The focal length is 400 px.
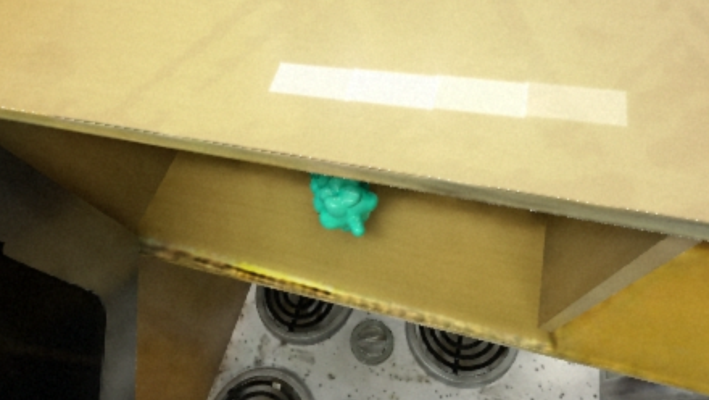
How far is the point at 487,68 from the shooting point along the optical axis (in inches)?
4.90

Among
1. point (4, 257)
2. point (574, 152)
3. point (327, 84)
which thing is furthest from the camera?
point (4, 257)

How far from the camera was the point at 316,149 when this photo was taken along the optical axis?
0.12 metres

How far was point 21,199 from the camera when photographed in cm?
20.9

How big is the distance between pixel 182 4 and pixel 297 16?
1.95 inches

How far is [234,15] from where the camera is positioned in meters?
0.15

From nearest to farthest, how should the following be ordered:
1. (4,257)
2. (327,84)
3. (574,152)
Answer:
1. (574,152)
2. (327,84)
3. (4,257)

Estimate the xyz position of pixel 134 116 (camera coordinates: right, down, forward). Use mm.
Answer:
(-73, -27, 133)

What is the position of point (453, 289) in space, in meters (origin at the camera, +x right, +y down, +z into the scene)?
(0.067, 0.060, 0.268)

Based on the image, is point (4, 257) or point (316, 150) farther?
point (4, 257)

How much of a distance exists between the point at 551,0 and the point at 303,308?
44.4 centimetres

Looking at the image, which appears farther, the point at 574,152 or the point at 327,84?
the point at 327,84

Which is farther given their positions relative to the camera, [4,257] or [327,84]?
[4,257]

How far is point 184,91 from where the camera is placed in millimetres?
136

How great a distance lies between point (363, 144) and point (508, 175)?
40 millimetres

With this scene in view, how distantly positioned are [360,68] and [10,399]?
8.08 inches

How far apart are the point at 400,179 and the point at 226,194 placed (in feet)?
0.80

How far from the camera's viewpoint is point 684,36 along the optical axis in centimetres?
12.1

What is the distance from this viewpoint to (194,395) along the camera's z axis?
1.485 feet

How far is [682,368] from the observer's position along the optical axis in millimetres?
231

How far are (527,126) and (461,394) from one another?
1.393 feet

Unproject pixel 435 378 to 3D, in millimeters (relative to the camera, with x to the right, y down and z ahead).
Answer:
(95, 207, 463)

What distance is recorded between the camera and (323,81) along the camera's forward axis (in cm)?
13.0
